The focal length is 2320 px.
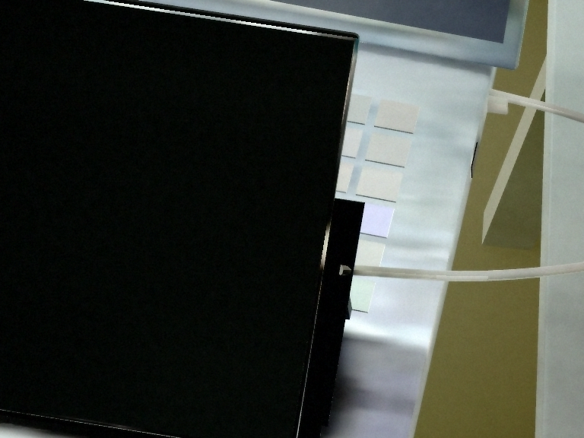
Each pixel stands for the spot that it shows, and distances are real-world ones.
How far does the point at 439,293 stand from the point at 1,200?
169 mm

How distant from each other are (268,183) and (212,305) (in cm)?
4.6

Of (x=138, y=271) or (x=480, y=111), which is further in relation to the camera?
(x=480, y=111)

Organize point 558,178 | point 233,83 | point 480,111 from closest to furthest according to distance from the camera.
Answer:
point 233,83 → point 480,111 → point 558,178

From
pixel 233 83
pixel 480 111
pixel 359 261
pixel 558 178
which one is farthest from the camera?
pixel 558 178

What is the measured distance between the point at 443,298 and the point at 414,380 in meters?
0.046

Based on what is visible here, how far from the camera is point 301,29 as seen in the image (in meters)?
0.767

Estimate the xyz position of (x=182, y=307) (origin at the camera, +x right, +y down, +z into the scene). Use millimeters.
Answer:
(-37, 30, 782)

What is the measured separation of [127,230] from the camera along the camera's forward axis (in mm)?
780

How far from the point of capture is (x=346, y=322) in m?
0.835

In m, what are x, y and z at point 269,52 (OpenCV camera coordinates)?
(-0.007, -0.055, 0.768)

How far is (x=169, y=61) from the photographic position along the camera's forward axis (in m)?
0.771

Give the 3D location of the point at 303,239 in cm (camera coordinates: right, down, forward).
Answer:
(0.4, 0.7, 77.6)

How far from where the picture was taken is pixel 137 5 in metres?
0.770

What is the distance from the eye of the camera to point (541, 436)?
0.946m

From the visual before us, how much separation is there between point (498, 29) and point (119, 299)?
0.704 feet

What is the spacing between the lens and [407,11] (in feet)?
2.997

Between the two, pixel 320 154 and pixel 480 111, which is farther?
pixel 480 111

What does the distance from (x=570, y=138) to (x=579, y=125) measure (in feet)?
0.034

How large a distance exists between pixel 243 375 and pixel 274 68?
0.343 feet

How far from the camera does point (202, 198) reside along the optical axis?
30.56 inches

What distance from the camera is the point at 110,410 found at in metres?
0.789

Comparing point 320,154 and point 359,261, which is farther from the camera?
point 359,261
